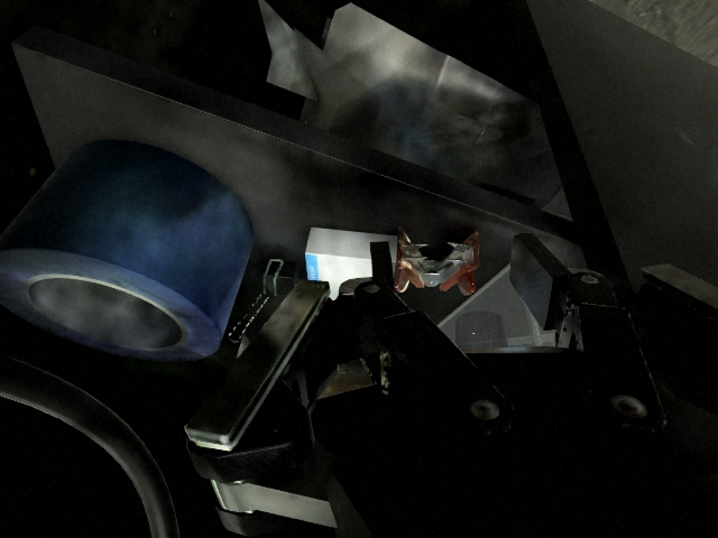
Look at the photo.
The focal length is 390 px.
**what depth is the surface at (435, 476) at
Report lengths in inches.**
Roughly 2.7in

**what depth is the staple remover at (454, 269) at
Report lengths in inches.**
Roughly 8.8in

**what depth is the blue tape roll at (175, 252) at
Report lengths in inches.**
Roughly 7.1in

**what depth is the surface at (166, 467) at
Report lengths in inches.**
Roughly 22.3in

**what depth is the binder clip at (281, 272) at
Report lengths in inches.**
Roughly 10.5in

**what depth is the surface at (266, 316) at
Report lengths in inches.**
Roughly 13.6in

